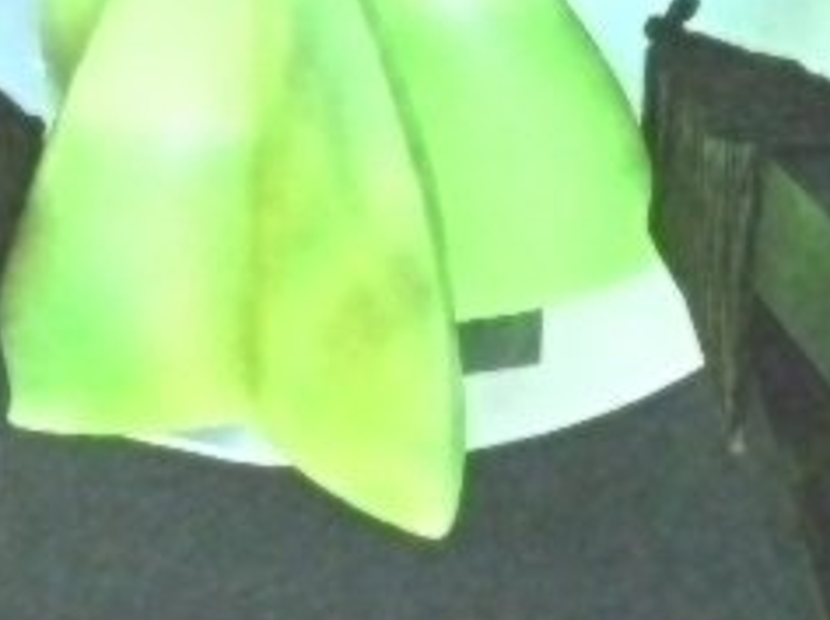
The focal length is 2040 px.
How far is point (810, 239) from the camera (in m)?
0.11
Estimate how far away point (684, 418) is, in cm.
29.7
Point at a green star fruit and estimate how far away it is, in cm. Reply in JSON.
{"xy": [313, 36], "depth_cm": 11.9}
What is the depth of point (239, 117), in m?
0.13
